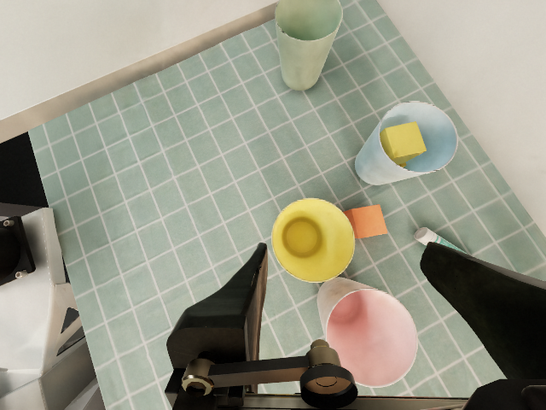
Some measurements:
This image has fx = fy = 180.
Of point x=20, y=359 and the yellow cup at x=302, y=239, the one in front from the camera's view is the yellow cup at x=302, y=239.
Comparing the green cup at x=300, y=49 and point x=110, y=191, the more distant object is point x=110, y=191.
Between point x=518, y=293 and the pink cup at x=345, y=310, the one that comes first in depth is point x=518, y=293.
Of the two, point x=39, y=0 and point x=196, y=128, the one nearest the camera is point x=196, y=128.
Point x=515, y=208 lies at roughly 0.239 m from the camera.
From where the picture was taken, point x=334, y=196 is about 0.250 m away.
Measured point to point, the green cup at x=300, y=49 and point x=334, y=196 are 0.181 m apart.
